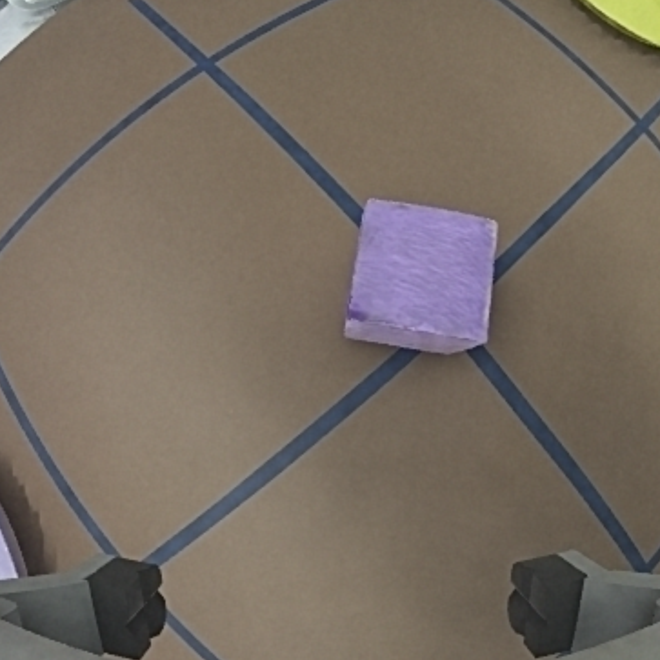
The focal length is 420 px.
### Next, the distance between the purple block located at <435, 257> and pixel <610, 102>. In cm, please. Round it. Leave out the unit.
24

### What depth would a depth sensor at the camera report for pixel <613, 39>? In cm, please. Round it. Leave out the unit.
26

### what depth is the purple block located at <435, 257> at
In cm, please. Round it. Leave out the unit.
17

